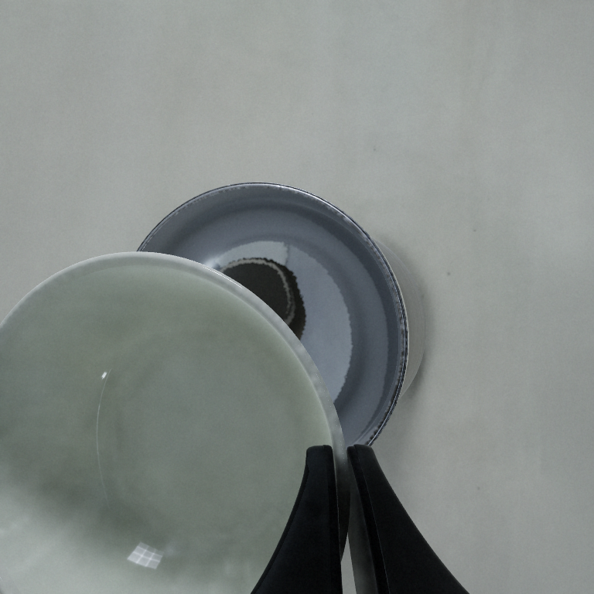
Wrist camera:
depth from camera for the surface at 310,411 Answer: 17.3 cm
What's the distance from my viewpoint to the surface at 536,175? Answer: 31.3 cm
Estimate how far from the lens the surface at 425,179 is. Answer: 33.2 cm
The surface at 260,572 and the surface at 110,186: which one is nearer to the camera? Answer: The surface at 260,572
